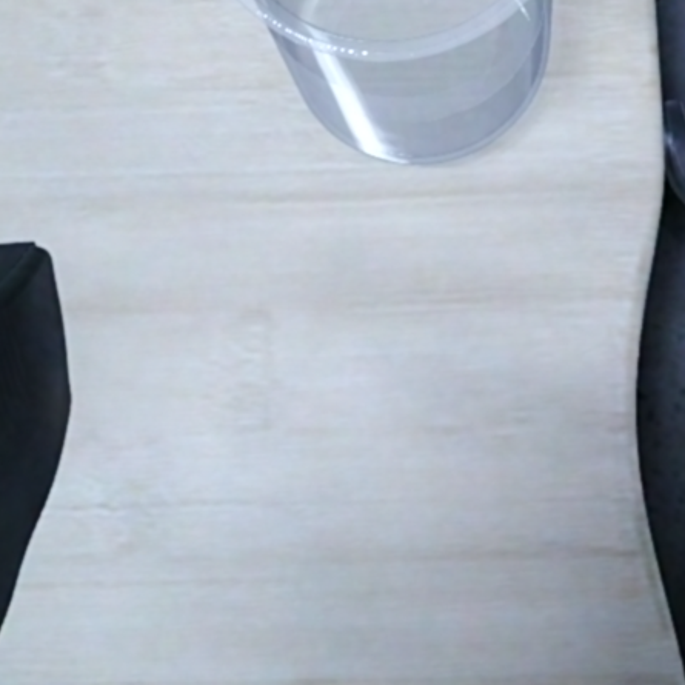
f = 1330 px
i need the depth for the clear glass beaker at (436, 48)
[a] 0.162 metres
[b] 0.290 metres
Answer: a
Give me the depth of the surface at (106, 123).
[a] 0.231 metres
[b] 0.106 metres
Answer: a
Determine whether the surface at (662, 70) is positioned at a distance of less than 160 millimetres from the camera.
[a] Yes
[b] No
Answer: b
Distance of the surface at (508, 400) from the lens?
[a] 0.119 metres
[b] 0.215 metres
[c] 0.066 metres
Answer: b
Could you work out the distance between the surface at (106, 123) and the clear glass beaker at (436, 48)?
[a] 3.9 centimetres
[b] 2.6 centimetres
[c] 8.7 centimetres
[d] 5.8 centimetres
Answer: c
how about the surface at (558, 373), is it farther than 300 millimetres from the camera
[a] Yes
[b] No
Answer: b
